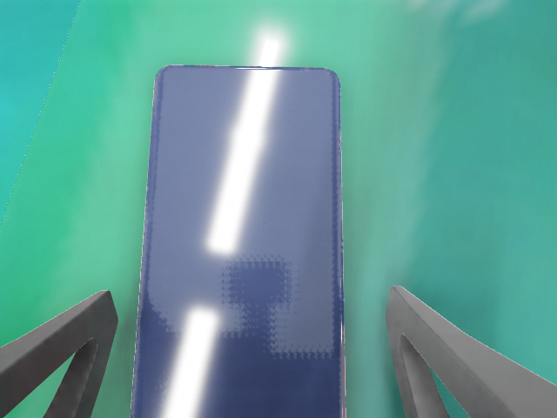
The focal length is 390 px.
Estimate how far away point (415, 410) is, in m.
0.101
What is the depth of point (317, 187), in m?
0.142
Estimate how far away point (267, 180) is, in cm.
14.2
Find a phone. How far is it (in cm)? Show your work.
Location: (225, 182)
Edges: (142, 241), (342, 241)
Size in pixels = 342 − 142 = 200 px
True size ≈ 7.2 cm
Distance = focal length × true size / size in pixels = 390 × 7.2 / 200 = 14.0 cm
